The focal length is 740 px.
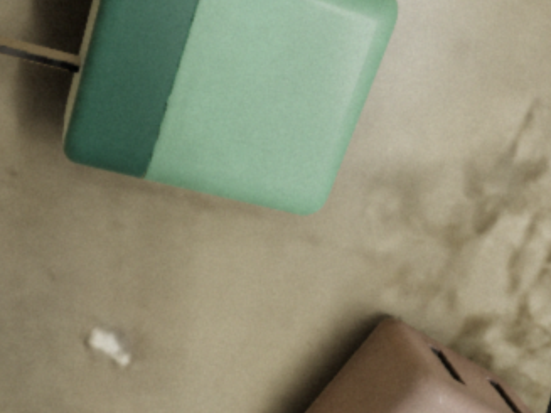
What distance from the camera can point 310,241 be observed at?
161mm

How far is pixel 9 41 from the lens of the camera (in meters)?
0.12

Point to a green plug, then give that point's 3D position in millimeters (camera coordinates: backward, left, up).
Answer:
(221, 75), at (-113, 8, 20)

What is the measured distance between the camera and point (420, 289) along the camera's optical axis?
17.3cm

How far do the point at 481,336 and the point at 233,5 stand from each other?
108 mm

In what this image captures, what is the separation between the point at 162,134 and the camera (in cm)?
11.5

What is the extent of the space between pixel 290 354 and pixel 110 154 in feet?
0.25

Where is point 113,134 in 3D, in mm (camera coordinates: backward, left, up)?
(-113, 25, 11)

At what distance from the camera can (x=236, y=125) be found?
4.63 inches

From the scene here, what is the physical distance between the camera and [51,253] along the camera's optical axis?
148 millimetres

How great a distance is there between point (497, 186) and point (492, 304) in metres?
0.03

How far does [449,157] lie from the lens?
160 millimetres

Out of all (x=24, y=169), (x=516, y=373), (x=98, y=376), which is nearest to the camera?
(x=24, y=169)

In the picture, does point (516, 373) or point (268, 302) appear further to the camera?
point (516, 373)

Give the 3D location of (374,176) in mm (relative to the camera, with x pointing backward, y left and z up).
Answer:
(-158, -20, 6)

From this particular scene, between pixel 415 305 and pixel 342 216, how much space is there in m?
0.03

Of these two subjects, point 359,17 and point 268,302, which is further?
point 268,302

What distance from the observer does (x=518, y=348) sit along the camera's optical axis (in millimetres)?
186
